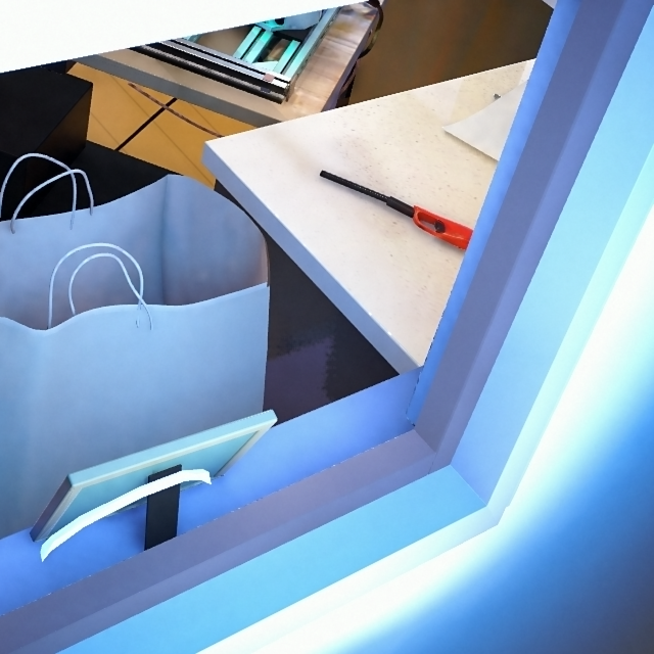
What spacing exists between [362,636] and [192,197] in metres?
0.638

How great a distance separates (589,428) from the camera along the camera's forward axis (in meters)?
1.258

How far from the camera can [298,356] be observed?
1865mm

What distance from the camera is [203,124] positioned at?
3470mm

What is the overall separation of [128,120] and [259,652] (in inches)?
97.43

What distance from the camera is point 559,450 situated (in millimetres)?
1247

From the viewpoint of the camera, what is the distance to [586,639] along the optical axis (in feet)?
5.987

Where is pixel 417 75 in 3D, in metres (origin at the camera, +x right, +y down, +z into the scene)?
(0.222, -0.618, 3.186)

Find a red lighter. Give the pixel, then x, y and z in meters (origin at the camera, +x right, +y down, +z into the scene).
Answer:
(448, 232), at (0.168, -0.131, 1.800)

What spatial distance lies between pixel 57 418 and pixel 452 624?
0.487 m

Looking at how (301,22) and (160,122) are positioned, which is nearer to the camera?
(301,22)

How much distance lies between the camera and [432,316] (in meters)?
1.688

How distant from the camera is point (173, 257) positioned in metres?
1.718

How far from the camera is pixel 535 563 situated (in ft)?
4.738

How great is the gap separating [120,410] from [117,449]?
0.056 meters

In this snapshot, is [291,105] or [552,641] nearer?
[552,641]

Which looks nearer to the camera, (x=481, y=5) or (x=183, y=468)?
(x=183, y=468)

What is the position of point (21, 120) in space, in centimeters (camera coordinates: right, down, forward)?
(-63.6, -43.1, 270.7)
